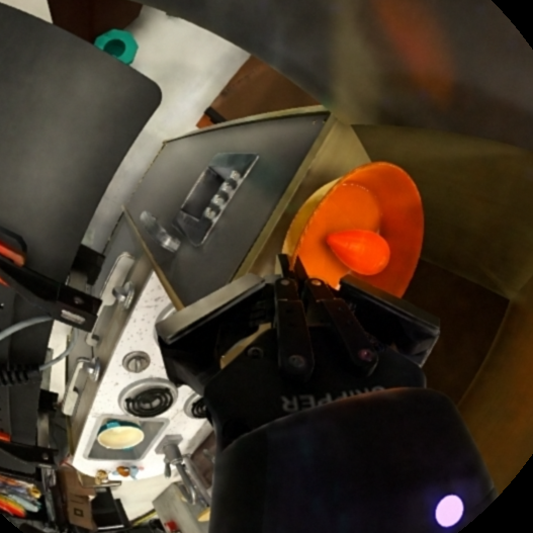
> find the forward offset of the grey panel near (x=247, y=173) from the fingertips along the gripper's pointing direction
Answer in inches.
5.5 in
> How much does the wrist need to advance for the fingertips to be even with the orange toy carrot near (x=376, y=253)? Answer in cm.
1.4 cm
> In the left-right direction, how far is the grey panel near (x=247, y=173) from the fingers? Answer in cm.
2.7 cm left
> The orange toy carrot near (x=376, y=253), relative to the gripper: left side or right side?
right
